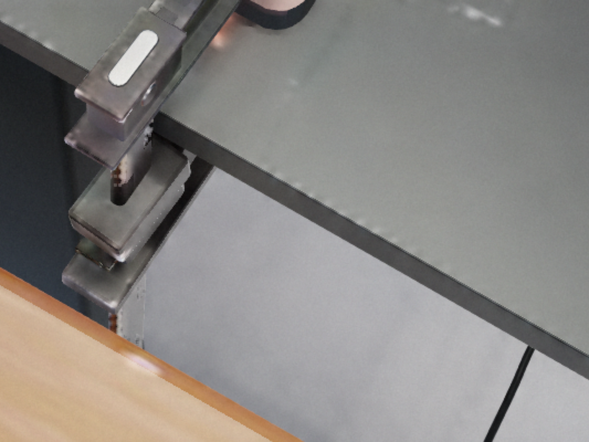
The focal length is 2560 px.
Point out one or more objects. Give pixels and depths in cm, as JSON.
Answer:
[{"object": "clamp", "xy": [144, 204], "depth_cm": 78.2}]

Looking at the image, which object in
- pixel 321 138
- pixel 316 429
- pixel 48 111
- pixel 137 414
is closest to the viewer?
pixel 137 414

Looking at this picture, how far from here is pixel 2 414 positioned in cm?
71.0

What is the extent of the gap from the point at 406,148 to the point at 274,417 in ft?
2.52

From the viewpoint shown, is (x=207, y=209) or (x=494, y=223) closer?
(x=494, y=223)

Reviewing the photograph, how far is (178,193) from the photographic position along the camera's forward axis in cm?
81.4

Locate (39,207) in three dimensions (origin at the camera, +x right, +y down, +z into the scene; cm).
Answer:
(-11.5, -0.6, 114.7)

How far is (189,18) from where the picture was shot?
0.72 metres

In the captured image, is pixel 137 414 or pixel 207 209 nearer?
pixel 137 414

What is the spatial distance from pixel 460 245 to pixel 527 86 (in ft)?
0.19

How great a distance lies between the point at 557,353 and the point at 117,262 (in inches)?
5.91

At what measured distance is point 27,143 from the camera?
108.7cm

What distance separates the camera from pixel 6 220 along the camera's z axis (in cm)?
118.9

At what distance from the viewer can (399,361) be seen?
5.022 ft

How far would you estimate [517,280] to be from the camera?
0.74m

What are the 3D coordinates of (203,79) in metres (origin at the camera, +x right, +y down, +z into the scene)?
(-0.027, -0.042, 0.764)

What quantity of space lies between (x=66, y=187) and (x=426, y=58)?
36.6 centimetres

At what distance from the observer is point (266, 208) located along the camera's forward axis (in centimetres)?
156.4
